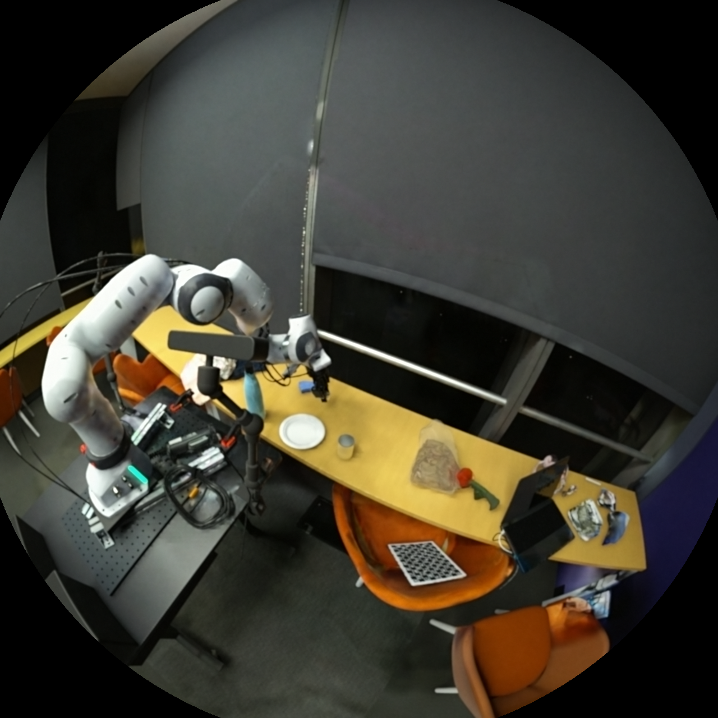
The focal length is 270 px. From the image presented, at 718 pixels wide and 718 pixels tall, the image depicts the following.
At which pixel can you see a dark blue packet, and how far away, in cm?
(611, 521), 59.3 cm

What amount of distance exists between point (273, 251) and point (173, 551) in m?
1.229

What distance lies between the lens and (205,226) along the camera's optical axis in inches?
50.70

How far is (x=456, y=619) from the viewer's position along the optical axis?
85.1 centimetres

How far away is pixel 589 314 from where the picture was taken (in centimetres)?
65.3

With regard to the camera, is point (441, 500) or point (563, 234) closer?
point (563, 234)

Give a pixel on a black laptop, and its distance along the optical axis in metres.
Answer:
[534,524], 0.674 metres

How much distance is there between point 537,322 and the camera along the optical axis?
76.4cm

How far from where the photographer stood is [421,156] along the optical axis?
684mm

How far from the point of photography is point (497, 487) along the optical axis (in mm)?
837

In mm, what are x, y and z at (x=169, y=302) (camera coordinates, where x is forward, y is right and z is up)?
(428, -380, 113)

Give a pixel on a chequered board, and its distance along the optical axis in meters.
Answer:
(433, 564), 0.720 meters

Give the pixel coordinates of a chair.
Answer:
(497, 625)

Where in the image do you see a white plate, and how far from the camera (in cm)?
(304, 428), 100.0 cm

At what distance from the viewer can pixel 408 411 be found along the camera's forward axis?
115.2cm

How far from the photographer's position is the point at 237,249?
125.1 cm

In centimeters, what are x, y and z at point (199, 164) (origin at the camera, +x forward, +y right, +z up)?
(108.3, -95.8, 116.6)

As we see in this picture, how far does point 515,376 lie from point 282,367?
1100mm

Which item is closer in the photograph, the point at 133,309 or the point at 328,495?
the point at 133,309

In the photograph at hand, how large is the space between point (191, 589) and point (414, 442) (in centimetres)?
93.5

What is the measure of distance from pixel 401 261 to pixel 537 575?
1986 mm

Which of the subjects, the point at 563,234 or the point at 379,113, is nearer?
the point at 563,234
